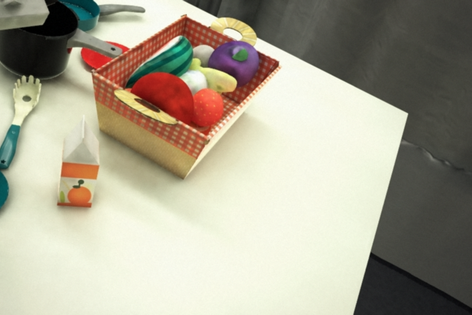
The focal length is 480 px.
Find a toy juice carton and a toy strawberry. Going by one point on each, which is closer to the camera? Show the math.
Toy juice carton: pixel (80, 157), depth: about 51.4 cm
Toy strawberry: pixel (207, 115), depth: about 64.6 cm
Depths: 51.4 < 64.6
Answer: toy juice carton
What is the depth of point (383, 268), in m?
1.75
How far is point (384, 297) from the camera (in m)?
1.65
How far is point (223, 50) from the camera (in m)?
0.72
